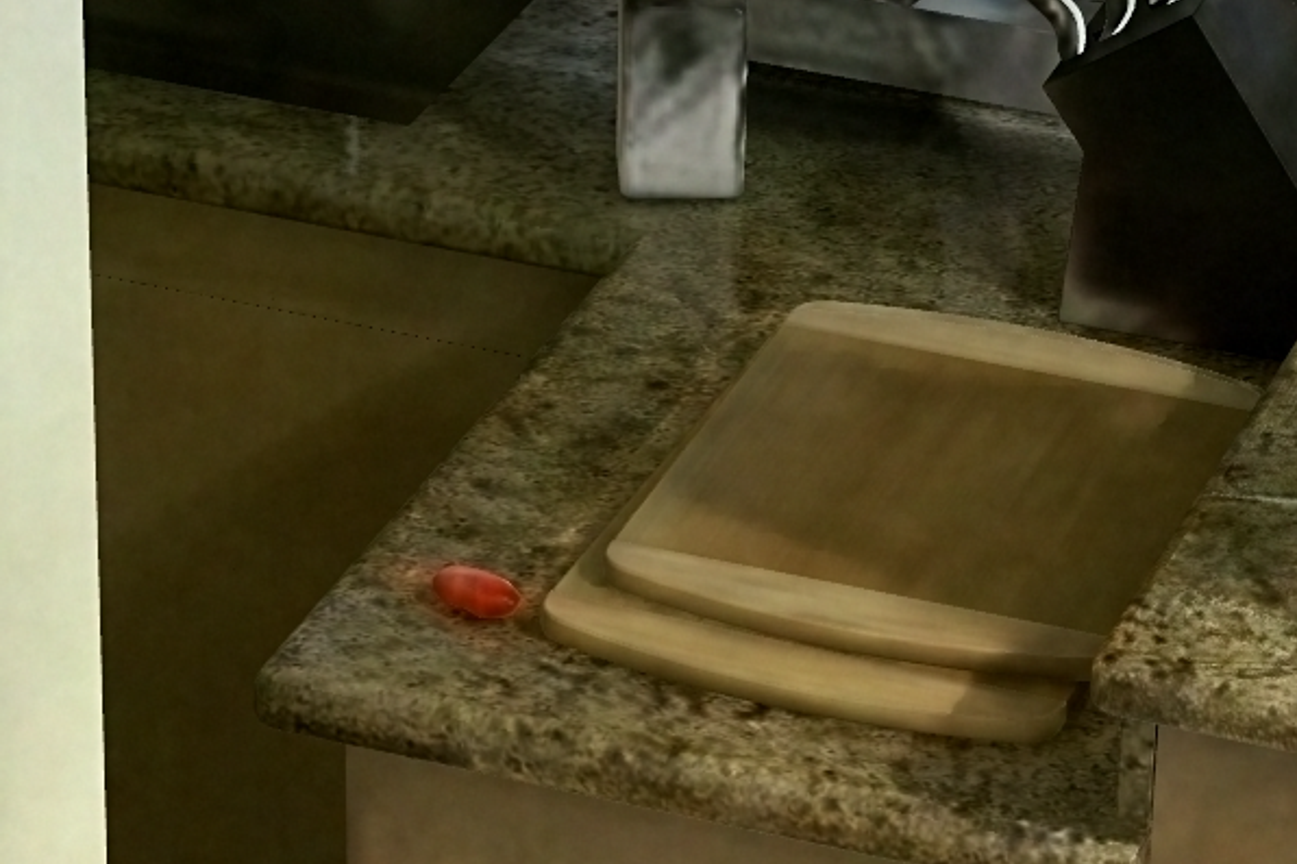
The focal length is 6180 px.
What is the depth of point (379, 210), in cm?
386.5
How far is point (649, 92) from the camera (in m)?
3.824
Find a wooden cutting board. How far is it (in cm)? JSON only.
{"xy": [721, 671], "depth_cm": 331.6}
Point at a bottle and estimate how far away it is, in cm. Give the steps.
Pixel: (699, 75)
Endpoints: (618, 80), (746, 80)
Apparent span = 746 - 618 = 128 px
Physical span: about 8.0 cm
Distance from the camera = focal length * physical span / apparent span = 6180 * 8.0 / 128 = 386.2 cm
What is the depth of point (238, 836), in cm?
416.3
